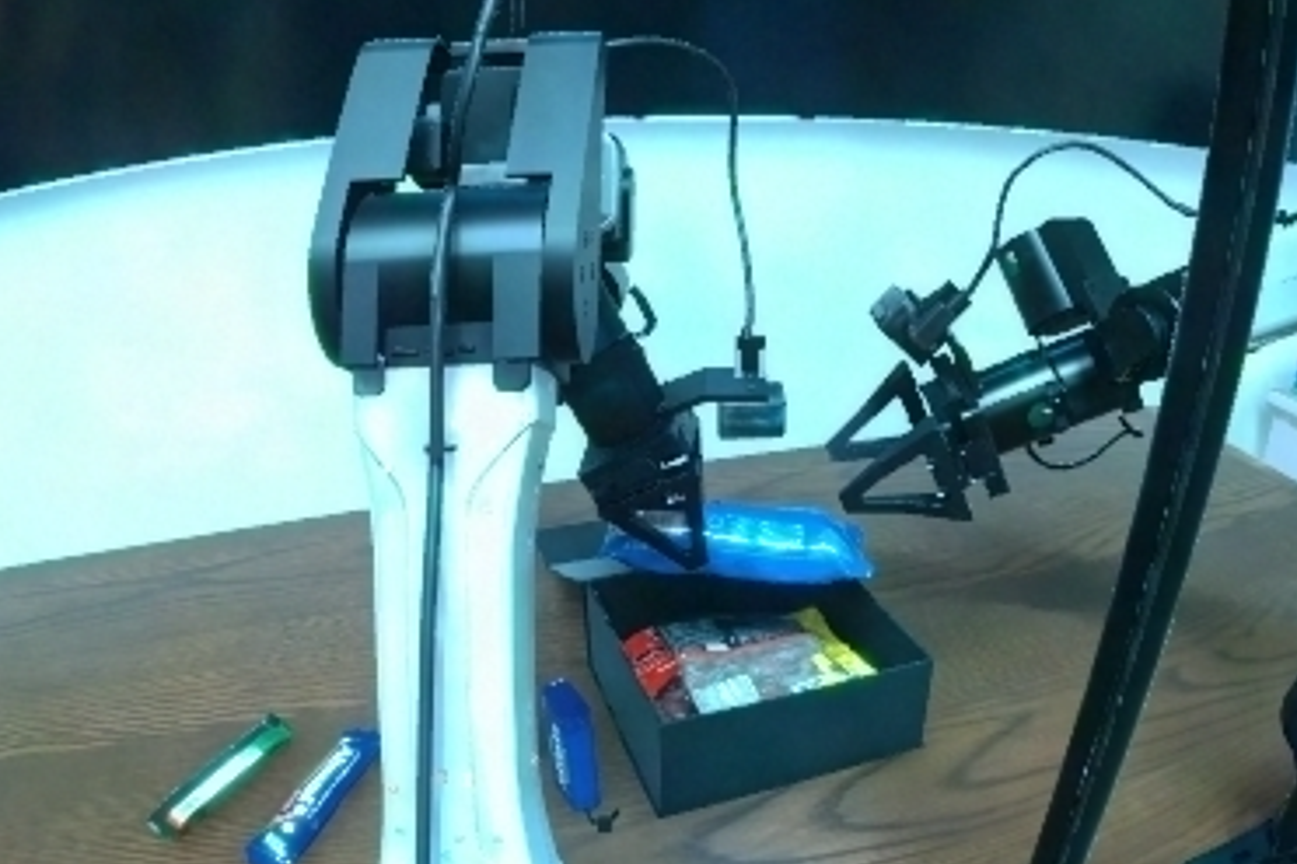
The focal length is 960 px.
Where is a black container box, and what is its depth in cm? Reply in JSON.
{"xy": [861, 725], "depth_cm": 63.3}
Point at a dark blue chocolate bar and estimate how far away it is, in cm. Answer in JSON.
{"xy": [337, 771], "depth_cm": 58.4}
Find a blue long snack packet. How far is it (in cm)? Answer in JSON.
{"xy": [770, 536], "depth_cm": 62.7}
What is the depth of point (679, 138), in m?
0.995
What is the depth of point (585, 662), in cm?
74.4
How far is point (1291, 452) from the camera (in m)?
1.497
